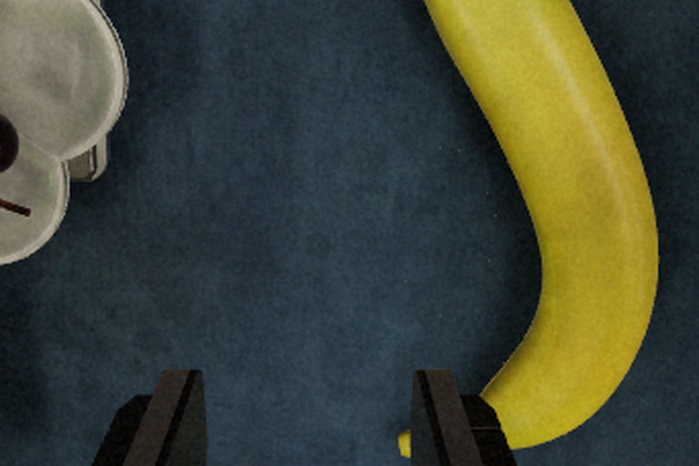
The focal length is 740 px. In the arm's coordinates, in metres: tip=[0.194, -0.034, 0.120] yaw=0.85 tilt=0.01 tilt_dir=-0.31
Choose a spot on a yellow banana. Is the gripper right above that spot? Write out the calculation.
Yellow banana: pixel (575, 366)
Going straight down, the gripper lands at: (314, 221)
Gap right in the picture: about 0.084 m
Gap up in the picture: about -0.038 m
Picture right, in the arm's axes = (cos(yaw), sin(yaw)) = (cos(0.85), sin(0.85)) = (0.660, 0.751)
Picture up, in the arm's axes = (-sin(yaw), cos(yaw)) = (-0.751, 0.660)
Move = gap right * picture right + gap up * picture up = 0.084 * (0.660, 0.751) + (-0.038) * (-0.751, 0.660) = (0.084, 0.038) m
Target = tip + move = (0.194, -0.034) + (0.084, 0.038) = (0.278, 0.004) m
Distance to move = sqrt(0.084^2 + 0.038^2) = 0.092 m
Lined up (within 0.02 m)? 0.092 >= 0.02, so no
